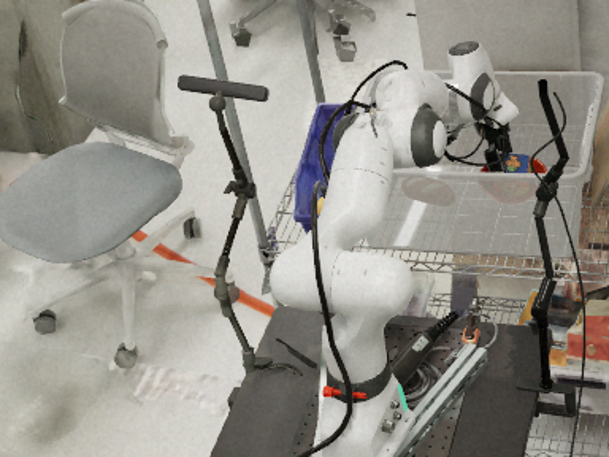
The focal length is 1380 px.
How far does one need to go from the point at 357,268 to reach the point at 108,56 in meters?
1.819

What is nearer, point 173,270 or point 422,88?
point 422,88

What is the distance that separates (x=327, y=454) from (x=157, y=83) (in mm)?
1596

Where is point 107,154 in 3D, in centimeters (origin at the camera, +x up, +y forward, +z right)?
(21.9, 413.2, -58.7)

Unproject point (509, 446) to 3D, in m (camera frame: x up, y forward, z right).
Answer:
(-0.407, 2.576, 0.383)

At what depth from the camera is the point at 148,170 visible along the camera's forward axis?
4032mm

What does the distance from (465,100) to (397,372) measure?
0.593 metres

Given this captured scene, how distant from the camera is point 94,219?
3896 millimetres

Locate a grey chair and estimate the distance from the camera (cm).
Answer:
[111, 72], 397.1 cm

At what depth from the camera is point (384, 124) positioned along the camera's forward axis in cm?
253.8

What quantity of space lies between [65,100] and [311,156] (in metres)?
1.110

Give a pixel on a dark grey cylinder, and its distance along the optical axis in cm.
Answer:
(424,345), 274.2 cm

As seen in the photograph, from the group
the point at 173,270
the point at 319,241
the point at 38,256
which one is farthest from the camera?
the point at 173,270

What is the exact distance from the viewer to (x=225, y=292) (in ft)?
8.988

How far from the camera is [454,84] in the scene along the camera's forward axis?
289.3 cm

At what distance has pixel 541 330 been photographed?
8.465 ft

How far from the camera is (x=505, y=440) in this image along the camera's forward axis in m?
2.590

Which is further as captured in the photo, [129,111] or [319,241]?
[129,111]

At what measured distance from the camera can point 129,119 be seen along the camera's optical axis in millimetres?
4051
